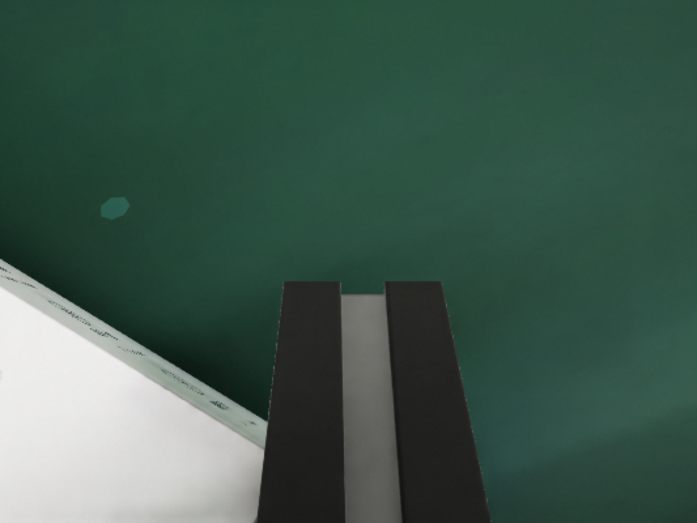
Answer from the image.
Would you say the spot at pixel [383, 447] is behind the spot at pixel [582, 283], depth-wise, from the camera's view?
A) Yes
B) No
B) No
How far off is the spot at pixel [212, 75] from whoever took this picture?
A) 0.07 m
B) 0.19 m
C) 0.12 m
B) 0.19 m
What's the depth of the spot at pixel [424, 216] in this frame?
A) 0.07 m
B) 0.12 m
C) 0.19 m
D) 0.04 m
C) 0.19 m
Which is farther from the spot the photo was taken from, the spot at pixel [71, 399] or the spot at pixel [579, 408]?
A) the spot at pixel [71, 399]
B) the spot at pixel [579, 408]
B) the spot at pixel [579, 408]
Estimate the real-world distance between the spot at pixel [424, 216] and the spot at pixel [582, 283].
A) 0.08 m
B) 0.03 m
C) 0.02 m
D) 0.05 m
B) 0.03 m
